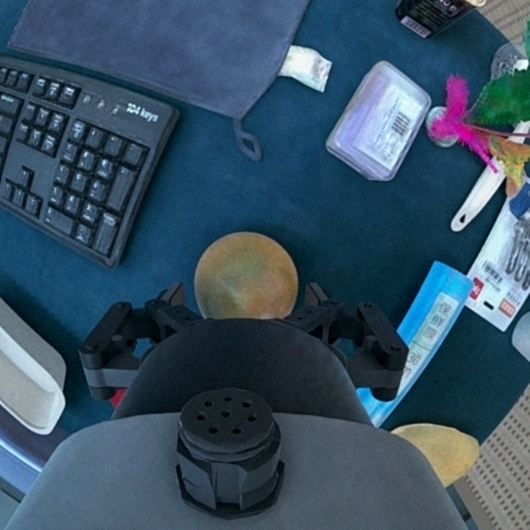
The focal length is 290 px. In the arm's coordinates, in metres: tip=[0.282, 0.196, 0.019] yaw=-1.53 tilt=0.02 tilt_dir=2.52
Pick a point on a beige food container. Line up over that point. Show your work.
Beige food container: pixel (31, 364)
Where the gripper would land: (245, 278)
Gap right in the picture ≈ -0.262 m
Gap up in the picture ≈ -0.118 m
Picture right, in the arm's axes = (cos(yaw), sin(yaw)) = (cos(-1.53), sin(-1.53)) = (0.041, -0.999)
Picture up, in the arm's axes = (-sin(yaw), cos(yaw)) = (0.999, 0.041)
Move = gap right × picture right + gap up × picture up = -0.262 × (0.041, -0.999) + (-0.118) × (0.999, 0.041) = (-0.129, 0.257) m
New position = tip + move = (0.282, 0.196) + (-0.129, 0.257) = (0.153, 0.453) m
Distance to move = √((-0.129)² + 0.257²) = 0.288 m
Lined up already (within 0.02 m)? 0.288 ≥ 0.02, so no
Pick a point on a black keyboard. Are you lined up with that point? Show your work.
Black keyboard: pixel (69, 151)
Where the gripper would land: (245, 278)
Gap right in the picture ≈ -0.145 m
Gap up in the picture ≈ 0.112 m
Picture right, in the arm's axes = (cos(yaw), sin(yaw)) = (cos(-1.53), sin(-1.53)) = (0.041, -0.999)
Picture up, in the arm's axes = (-sin(yaw), cos(yaw)) = (0.999, 0.041)
Move = gap right × picture right + gap up × picture up = -0.145 × (0.041, -0.999) + 0.112 × (0.999, 0.041) = (0.106, 0.149) m
New position = tip + move = (0.282, 0.196) + (0.106, 0.149) = (0.388, 0.345) m
Distance to move = √(0.106² + 0.149²) = 0.183 m
Lined up (within 0.02 m)? 0.183 ≥ 0.02, so no
